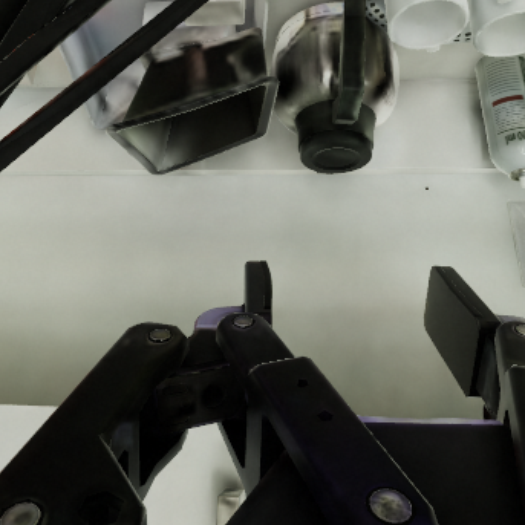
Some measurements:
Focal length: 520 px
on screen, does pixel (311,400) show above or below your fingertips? below
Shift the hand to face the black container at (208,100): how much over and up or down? 7.5 cm left / 1.6 cm up
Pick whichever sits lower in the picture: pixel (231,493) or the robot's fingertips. pixel (231,493)
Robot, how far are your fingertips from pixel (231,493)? 20.1 cm
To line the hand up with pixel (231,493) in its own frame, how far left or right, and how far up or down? 4.1 cm left / 17.5 cm down
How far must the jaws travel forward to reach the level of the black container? 41.9 cm
